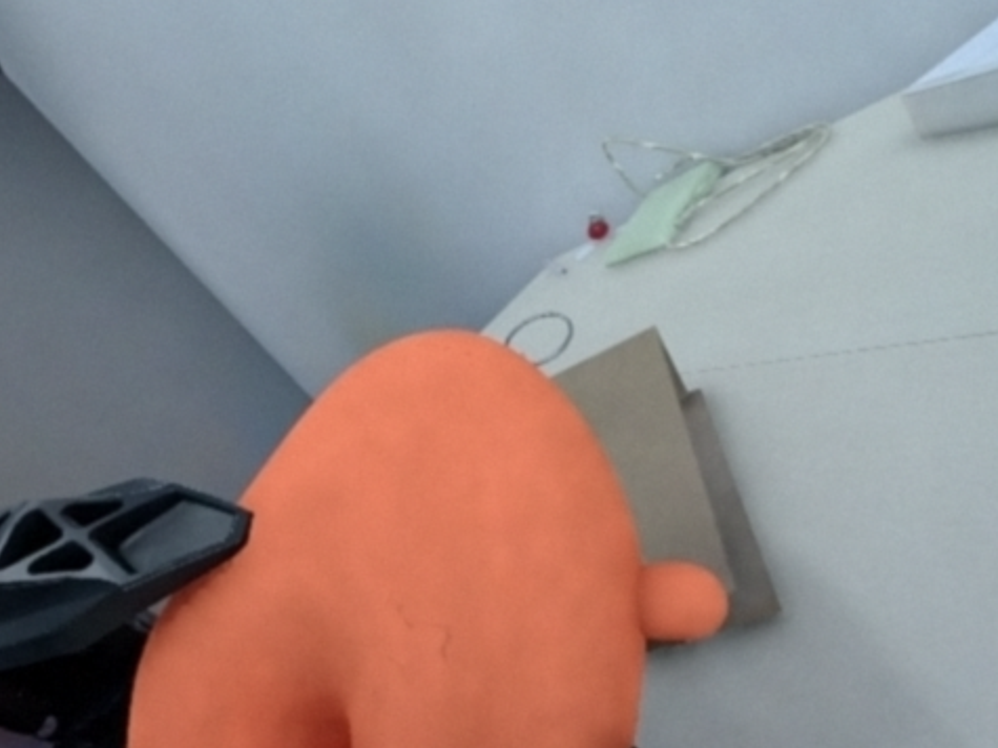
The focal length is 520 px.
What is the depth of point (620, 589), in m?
0.08
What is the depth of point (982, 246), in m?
0.25
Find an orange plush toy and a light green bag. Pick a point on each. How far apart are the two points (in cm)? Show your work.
Orange plush toy: pixel (480, 557), depth ≈ 7.2 cm
Light green bag: pixel (679, 200), depth ≈ 60.7 cm
Difference in the image plane ≈ 26.7 cm
Depth difference = 60.7 - 7.2 = 53.5 cm
Distance = √(difference in the image plane² + depth difference²) = √(26.7² + 53.5²) = 59.8 cm
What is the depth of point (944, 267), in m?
0.25
